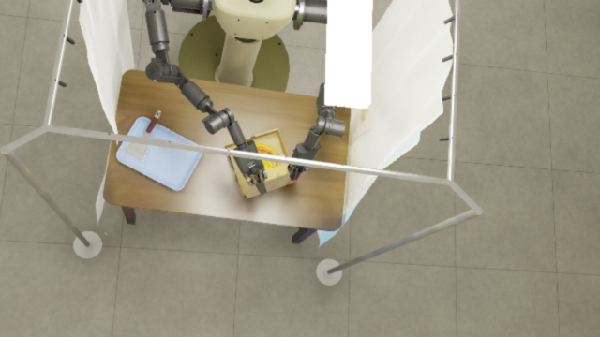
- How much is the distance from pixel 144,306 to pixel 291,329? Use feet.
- 2.5 ft
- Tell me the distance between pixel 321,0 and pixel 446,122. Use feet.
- 5.2 ft
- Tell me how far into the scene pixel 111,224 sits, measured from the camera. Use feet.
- 12.0 ft
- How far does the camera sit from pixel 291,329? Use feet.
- 12.2 ft
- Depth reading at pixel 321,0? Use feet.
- 9.3 ft
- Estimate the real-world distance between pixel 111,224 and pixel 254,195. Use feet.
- 3.4 ft
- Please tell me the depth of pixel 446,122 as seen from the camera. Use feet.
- 13.6 ft
